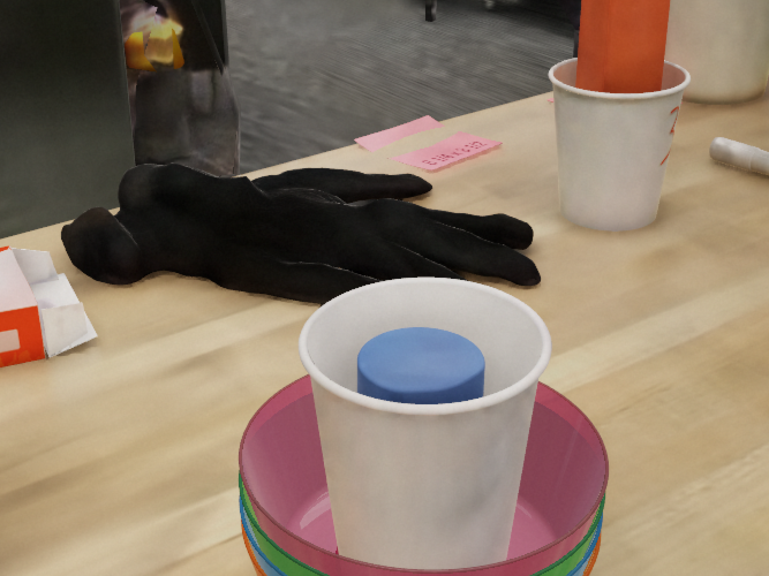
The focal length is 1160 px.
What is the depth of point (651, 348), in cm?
57.2
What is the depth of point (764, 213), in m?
0.706
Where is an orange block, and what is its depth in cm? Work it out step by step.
Pixel: (624, 39)
Edges: (580, 17), (667, 23)
Span in the image = √((667 − 580)² + (23 − 17)²) = 87 px
Physical span ≈ 5.0 cm
Distance from the camera = focal length × physical span / span in the image = 1160 × 5.0 / 87 = 66.7 cm
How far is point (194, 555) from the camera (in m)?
0.450
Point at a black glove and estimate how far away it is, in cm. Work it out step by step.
Pixel: (171, 209)
Edges: (62, 227), (531, 242)
Span in the image = √((531 − 62)² + (242 − 227)²) = 469 px
Physical span ≈ 27.1 cm
Distance from the camera = focal length × physical span / span in the image = 1160 × 27.1 / 469 = 67.0 cm
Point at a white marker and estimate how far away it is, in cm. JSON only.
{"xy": [768, 163], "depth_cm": 74.8}
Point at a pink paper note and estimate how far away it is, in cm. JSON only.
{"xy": [460, 143], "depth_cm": 83.5}
